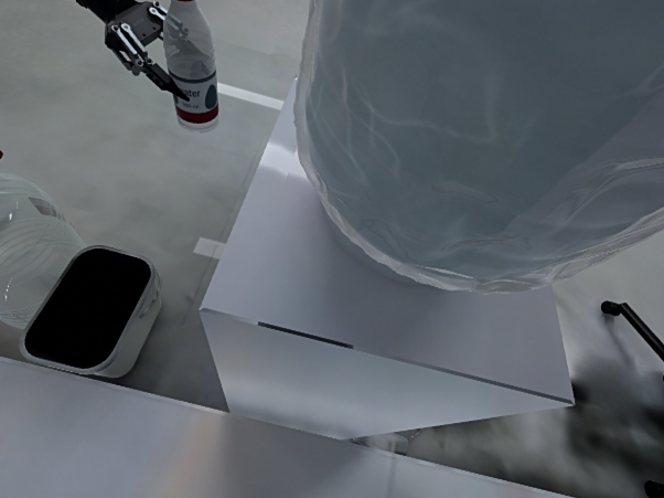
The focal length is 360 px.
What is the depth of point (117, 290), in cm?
105.2
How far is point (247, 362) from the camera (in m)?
0.379
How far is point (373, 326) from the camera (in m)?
0.282
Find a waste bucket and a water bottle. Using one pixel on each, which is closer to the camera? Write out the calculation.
Waste bucket: pixel (70, 331), depth ≈ 90.2 cm
Water bottle: pixel (183, 50), depth ≈ 44.3 cm
Depths: 44.3 < 90.2
Closer to the camera: water bottle
